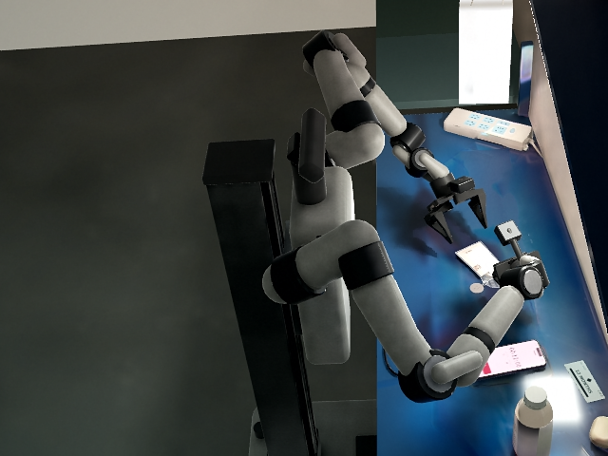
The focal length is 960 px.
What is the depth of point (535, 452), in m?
1.734
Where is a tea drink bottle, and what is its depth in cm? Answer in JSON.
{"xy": [540, 422], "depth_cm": 167.4}
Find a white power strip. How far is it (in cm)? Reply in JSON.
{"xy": [472, 123], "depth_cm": 249.4}
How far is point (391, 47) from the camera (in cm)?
286.0
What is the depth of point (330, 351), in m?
1.995
